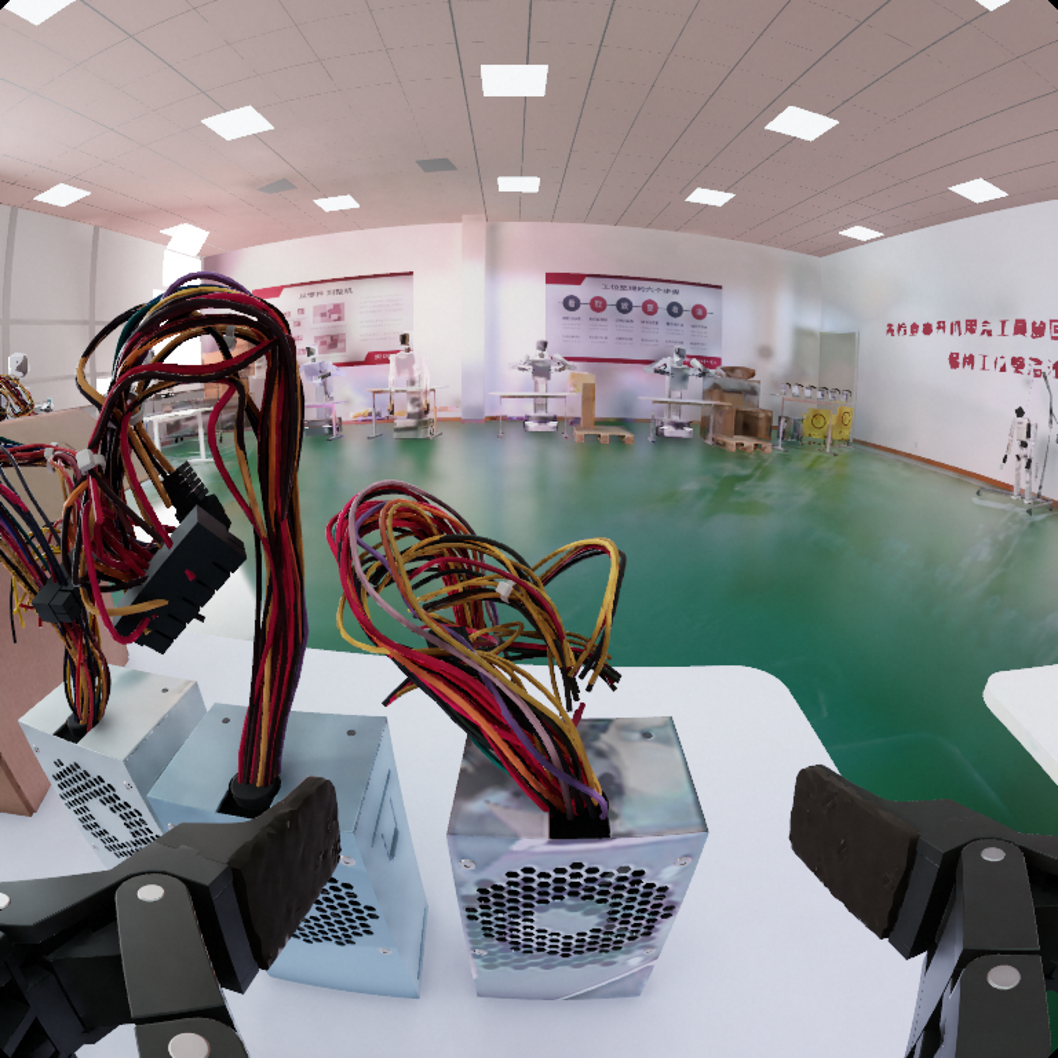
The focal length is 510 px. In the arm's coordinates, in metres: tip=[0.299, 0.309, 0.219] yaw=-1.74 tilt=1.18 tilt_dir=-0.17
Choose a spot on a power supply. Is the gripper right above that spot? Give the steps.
Power supply: at (383, 948)
Where the gripper would land: (544, 1036)
Offset right in the image ≈ -0.069 m
Offset up in the image ≈ 0.018 m
Image right, in the arm's axes = (cos(yaw), sin(yaw)) = (cos(-1.74), sin(-1.74)) = (-0.168, -0.986)
Image up, in the arm's axes = (-sin(yaw), cos(yaw)) = (0.986, -0.168)
Move = offset right × image right + offset up × image up = -0.069 × (-0.168, -0.986) + 0.018 × (0.986, -0.168) = (0.029, 0.065) m
New position = tip + move = (0.299, 0.309) + (0.029, 0.065) = (0.328, 0.374) m
Length of the move = √(0.029² + 0.065²) = 0.071 m
Lined up (within 0.02 m)? 0.071 ≥ 0.02, so no
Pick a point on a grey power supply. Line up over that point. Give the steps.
Grey power supply: at (573, 824)
Where the gripper would land: (544, 1036)
Offset right in the image ≈ 0.007 m
Offset up in the image ≈ 0.032 m
Image right, in the arm's axes = (cos(yaw), sin(yaw)) = (cos(-1.74), sin(-1.74)) = (-0.168, -0.986)
Image up, in the arm's axes = (-sin(yaw), cos(yaw)) = (0.986, -0.168)
Move = offset right × image right + offset up × image up = 0.007 × (-0.168, -0.986) + 0.032 × (0.986, -0.168) = (0.030, -0.012) m
New position = tip + move = (0.299, 0.309) + (0.030, -0.012) = (0.329, 0.297) m
Length of the move = √(0.030² + (-0.012)²) = 0.032 m
Lined up already (within 0.02 m)? 0.032 ≥ 0.02, so no
